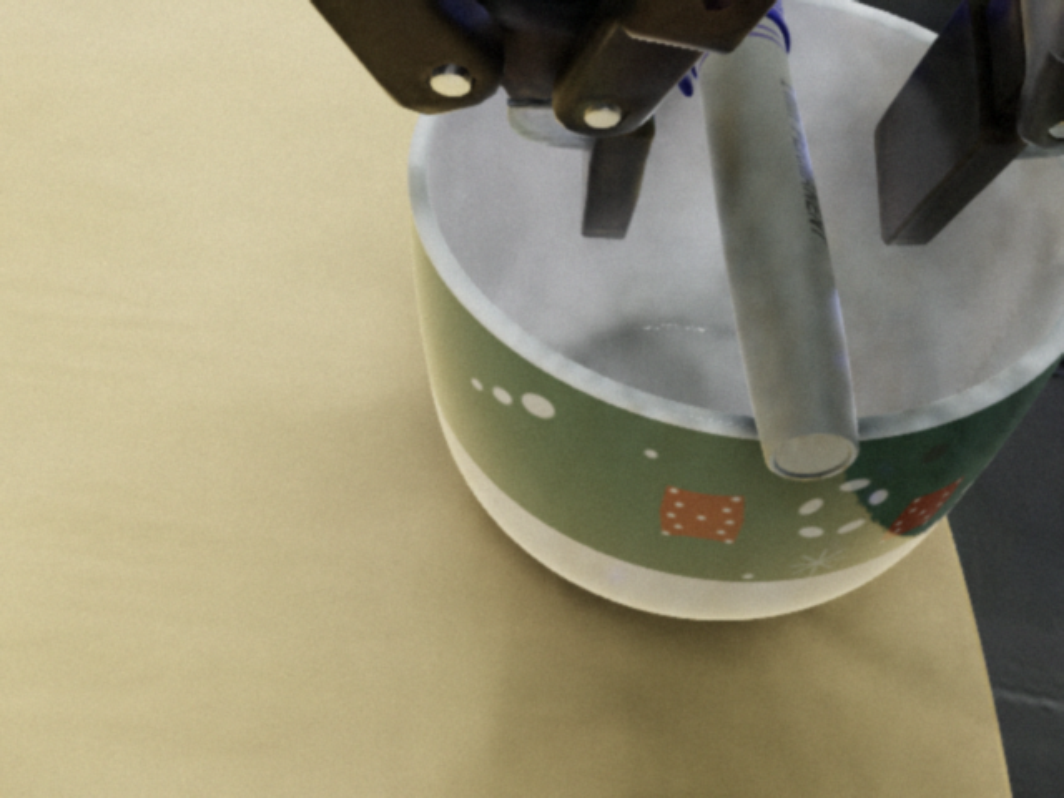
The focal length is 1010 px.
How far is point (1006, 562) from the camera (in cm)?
106.1
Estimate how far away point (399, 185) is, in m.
0.304
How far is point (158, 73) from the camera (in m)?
0.335
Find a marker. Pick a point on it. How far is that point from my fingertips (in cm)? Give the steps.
Where the fingertips would meet: pixel (747, 190), depth ≈ 17.0 cm
Marker: pixel (742, 162), depth ≈ 15.3 cm
Forward = object depth - fingertip depth = 15.3 - 17.0 = -1.7 cm
Right of the fingertips ≈ -0.4 cm
Down from the fingertips ≈ -0.1 cm
Distance = √(forward² + right² + down²) = √((-1.7)² + (-0.4)² + (-0.1)²) = 1.7 cm
